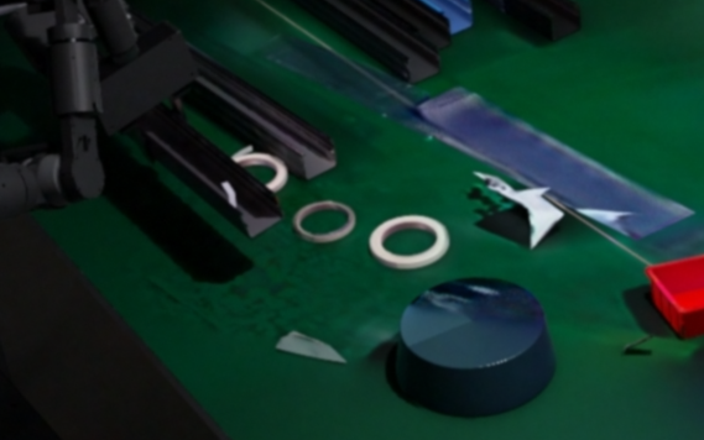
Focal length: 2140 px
Operator: Estimate, in the real 3D scene, the distance from the large dark cylinder located at x=496, y=359 to the long dark channel located at x=177, y=147.
(A) 1.30 m
(B) 0.66 m
Robot: (B) 0.66 m
Operator: Estimate, in the real 3D scene, the distance from the translucent plastic sheet located at x=543, y=163 to the white tape roll located at x=426, y=260.
(A) 0.04 m
(B) 0.28 m
(C) 0.08 m
(D) 0.15 m
Robot: (B) 0.28 m
Operator: Estimate, in the real 3D scene, the distance from the spot at x=598, y=218 to the spot at x=234, y=101.
(A) 2.35 m
(B) 0.65 m
(C) 1.23 m
(D) 0.34 m
Robot: (B) 0.65 m
Operator: Estimate, in the real 3D scene, the distance from the spot at x=11, y=397 to the spot at x=277, y=59.
(A) 1.02 m
(B) 0.71 m
Robot: (B) 0.71 m
Operator: Estimate, in the real 3D scene, the distance from the spot at x=158, y=98 to the spot at x=674, y=272.
(A) 0.35 m
(B) 1.62 m
(C) 0.75 m
Robot: (C) 0.75 m
Operator: How much larger is the depth of the long dark channel located at x=177, y=147 than that of the large dark cylinder located at x=496, y=359?
(A) 0.42 m
(B) 0.89 m
(C) 1.87 m
Robot: (A) 0.42 m
Operator: The white tape roll located at x=426, y=260 — depth?
(A) 1.59 m
(B) 2.90 m
(C) 0.47 m
(D) 0.87 m
Robot: (B) 2.90 m
